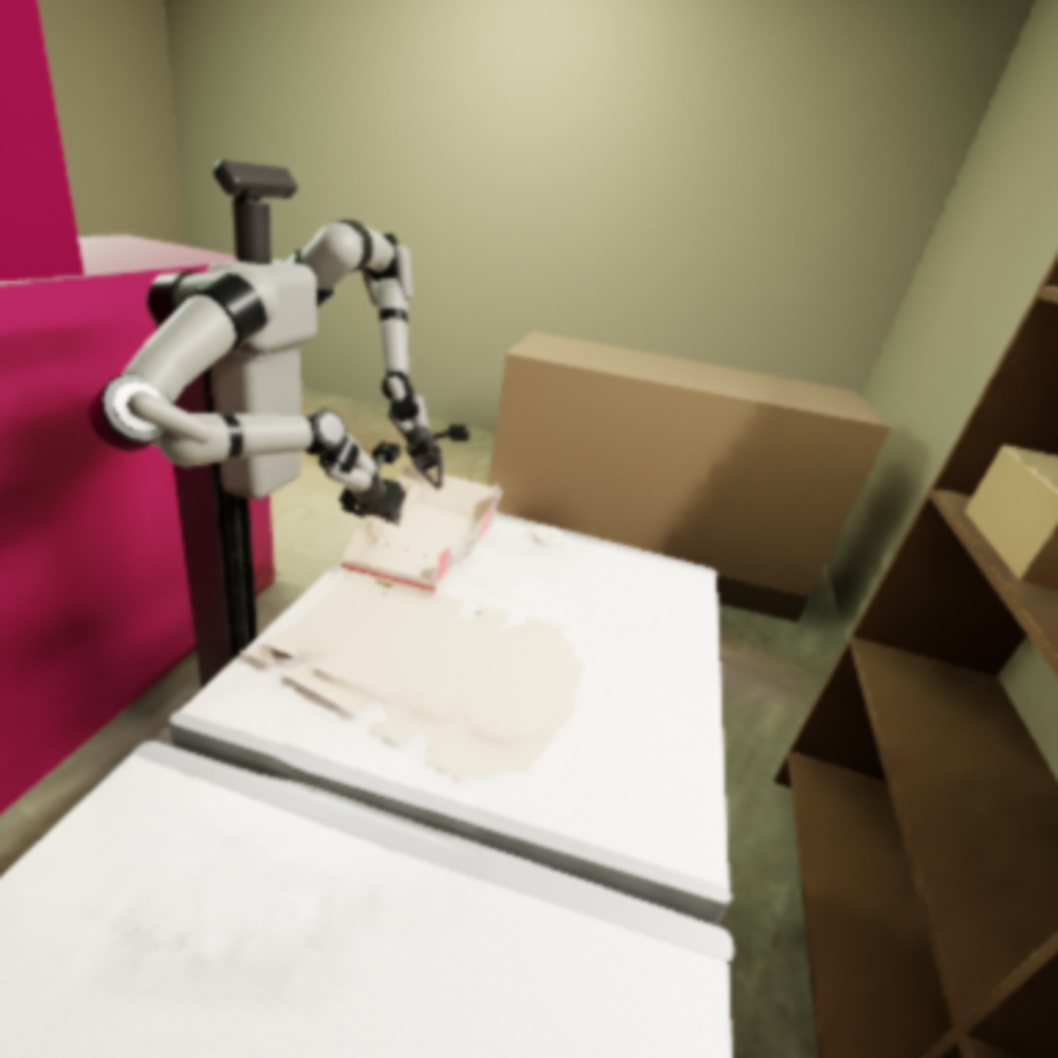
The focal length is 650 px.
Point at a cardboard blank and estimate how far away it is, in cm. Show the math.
Position in the image: (494, 673)
Edges: (311, 609), (572, 696)
Apparent span = sqrt((572 - 311)**2 + (696 - 609)**2) = 275 px
Physical span ~ 43.7 cm
Depth = focal length * physical span / apparent span = 650 * 43.7 / 275 = 103.3 cm
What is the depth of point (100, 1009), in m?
0.55
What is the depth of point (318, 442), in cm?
102.4
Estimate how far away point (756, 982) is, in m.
1.52
